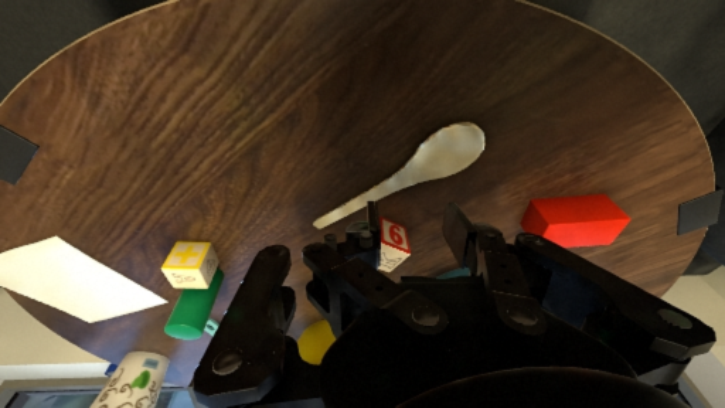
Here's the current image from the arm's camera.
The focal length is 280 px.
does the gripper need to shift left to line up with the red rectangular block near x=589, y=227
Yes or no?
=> No
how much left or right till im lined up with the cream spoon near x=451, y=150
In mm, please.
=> 32 mm right
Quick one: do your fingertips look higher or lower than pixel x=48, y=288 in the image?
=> Higher
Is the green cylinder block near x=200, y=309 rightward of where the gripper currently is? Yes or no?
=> No
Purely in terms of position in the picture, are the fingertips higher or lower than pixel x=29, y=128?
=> Lower
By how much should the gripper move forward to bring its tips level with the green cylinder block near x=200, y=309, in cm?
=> About 3 cm
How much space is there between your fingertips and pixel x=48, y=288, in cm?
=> About 37 cm
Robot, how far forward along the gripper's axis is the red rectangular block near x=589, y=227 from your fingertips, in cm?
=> About 2 cm
